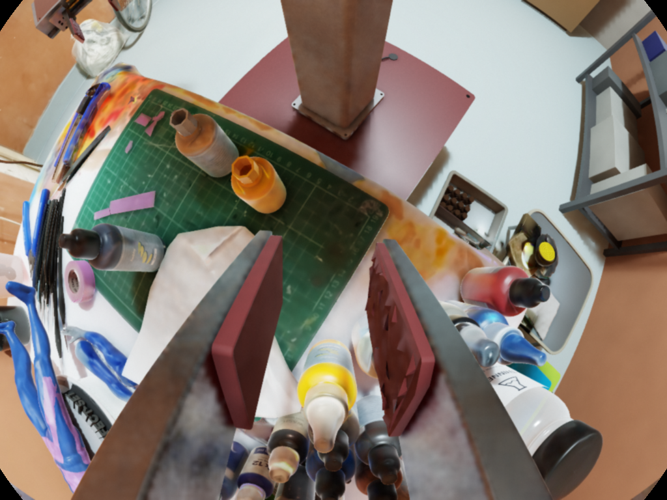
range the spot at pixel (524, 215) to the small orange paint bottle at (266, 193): 30.6 inches.
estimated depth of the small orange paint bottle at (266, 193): 6.7 inches.
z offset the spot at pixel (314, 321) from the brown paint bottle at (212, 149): 1.3 inches.
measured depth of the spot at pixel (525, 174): 36.8 inches.
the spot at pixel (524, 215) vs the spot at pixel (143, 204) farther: The spot at pixel (524, 215).
